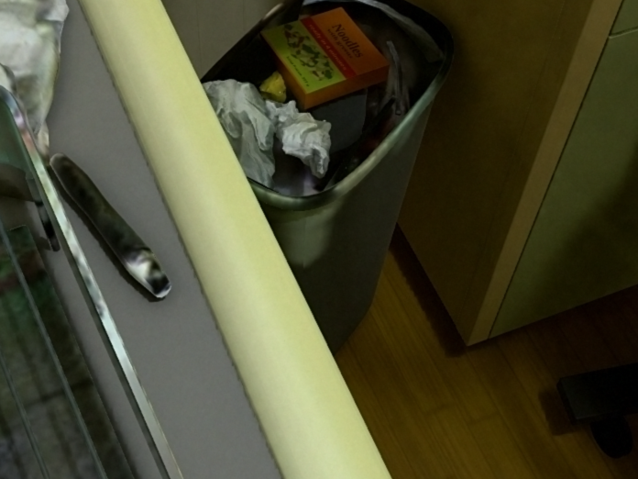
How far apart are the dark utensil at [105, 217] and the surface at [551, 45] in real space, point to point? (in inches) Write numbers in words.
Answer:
Twenty-three inches.
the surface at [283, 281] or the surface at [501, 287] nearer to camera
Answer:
The surface at [283, 281].
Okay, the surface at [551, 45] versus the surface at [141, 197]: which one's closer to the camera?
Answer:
The surface at [141, 197].
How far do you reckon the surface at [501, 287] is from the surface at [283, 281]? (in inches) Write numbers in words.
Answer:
Thirty-three inches.
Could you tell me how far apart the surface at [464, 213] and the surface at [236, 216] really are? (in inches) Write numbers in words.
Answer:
Thirty-one inches.
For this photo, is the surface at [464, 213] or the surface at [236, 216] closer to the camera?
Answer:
The surface at [236, 216].
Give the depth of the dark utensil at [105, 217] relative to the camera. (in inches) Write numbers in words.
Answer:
Twenty-four inches.
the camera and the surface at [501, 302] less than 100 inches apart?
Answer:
Yes.
